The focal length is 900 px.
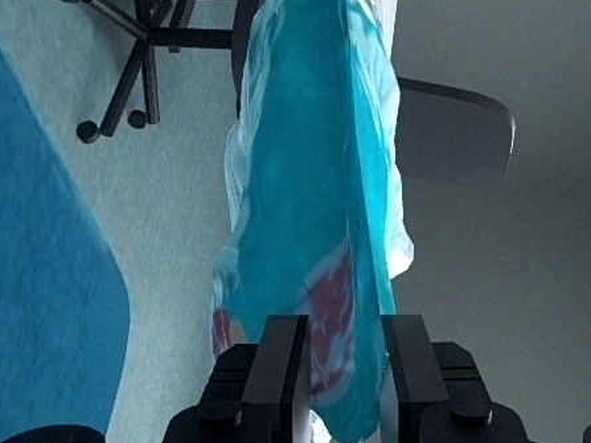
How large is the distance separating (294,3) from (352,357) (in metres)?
0.088

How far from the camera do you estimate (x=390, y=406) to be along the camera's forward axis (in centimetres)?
12.9

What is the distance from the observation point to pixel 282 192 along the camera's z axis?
184 mm

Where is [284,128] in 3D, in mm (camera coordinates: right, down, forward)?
(-2, -19, 188)

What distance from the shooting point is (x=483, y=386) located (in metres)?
0.129

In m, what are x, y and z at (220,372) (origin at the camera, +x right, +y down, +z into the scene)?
(-0.011, 0.022, 0.137)

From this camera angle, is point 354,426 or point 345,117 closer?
point 354,426

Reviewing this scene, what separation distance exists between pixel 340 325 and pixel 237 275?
1.49 inches

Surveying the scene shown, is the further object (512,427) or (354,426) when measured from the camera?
(354,426)

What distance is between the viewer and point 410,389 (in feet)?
0.390

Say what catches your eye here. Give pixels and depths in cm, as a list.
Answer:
- snack bag [331, 253]: 17.2 cm

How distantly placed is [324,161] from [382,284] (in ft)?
0.090

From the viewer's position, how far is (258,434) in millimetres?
106

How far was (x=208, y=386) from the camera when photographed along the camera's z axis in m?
0.132

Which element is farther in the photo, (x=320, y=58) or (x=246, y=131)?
(x=246, y=131)

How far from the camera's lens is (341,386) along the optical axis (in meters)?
0.152

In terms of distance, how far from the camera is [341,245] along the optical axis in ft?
0.564

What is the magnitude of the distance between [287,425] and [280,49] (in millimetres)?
102
